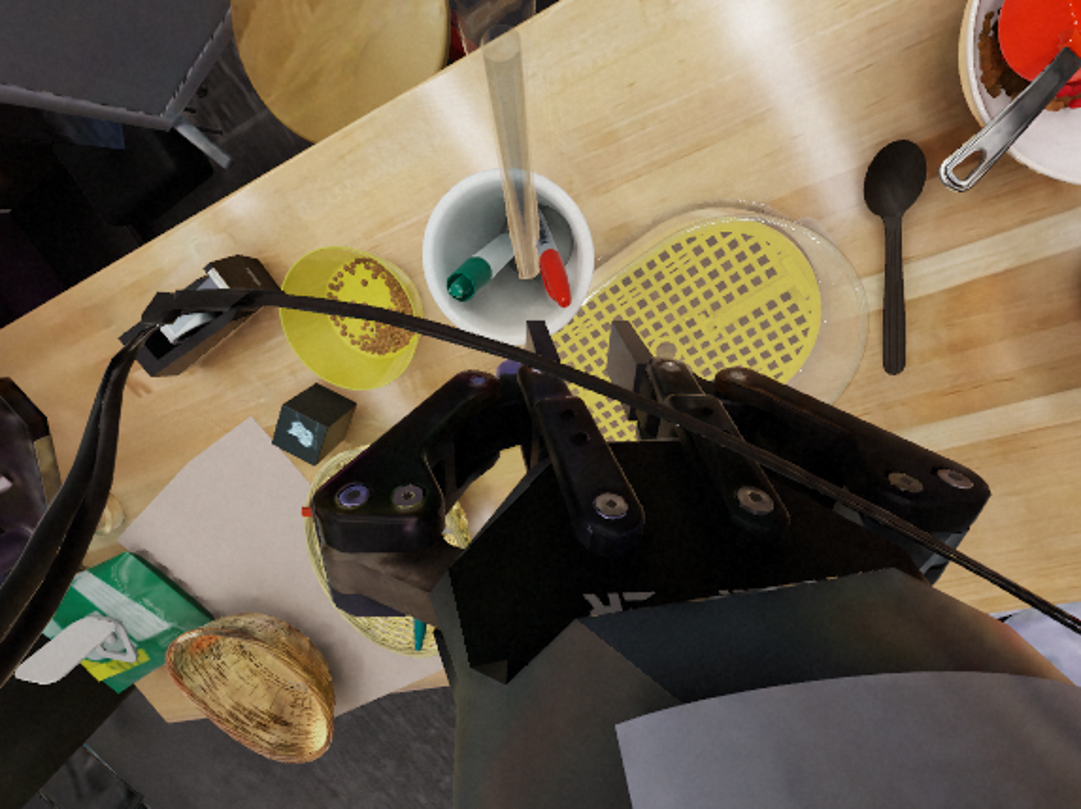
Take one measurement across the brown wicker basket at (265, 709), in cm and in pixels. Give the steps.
Physical size ≈ 20.9 cm
Opposite edges: (201, 626), (329, 744)
Apparent size = sqrt((329 - 201)^2 + (744 - 626)^2) = 174 px
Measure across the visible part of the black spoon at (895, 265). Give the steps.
Physical size ≈ 16.7 cm
Opposite edges: (895, 141), (895, 374)
Apparent size = 374 - 141 = 233 px
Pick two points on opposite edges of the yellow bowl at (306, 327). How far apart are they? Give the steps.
Physical size ≈ 10.6 cm
Opposite edges: (287, 340), (409, 365)
Apparent size = sqrt((409 - 287)^2 + (365 - 340)^2) = 125 px
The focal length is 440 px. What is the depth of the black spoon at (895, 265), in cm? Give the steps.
Depth = focal length * physical size / apparent size = 440 * 16.7 / 233 = 31.5 cm
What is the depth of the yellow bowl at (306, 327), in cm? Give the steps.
Depth = focal length * physical size / apparent size = 440 * 10.6 / 125 = 37.3 cm
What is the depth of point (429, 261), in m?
0.236
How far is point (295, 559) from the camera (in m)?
0.521
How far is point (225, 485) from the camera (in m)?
0.502
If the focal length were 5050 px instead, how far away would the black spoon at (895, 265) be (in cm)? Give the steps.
Depth = focal length * physical size / apparent size = 5050 * 16.7 / 233 = 362.0 cm
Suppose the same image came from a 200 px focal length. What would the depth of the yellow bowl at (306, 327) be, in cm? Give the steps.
Depth = focal length * physical size / apparent size = 200 * 10.6 / 125 = 17.0 cm
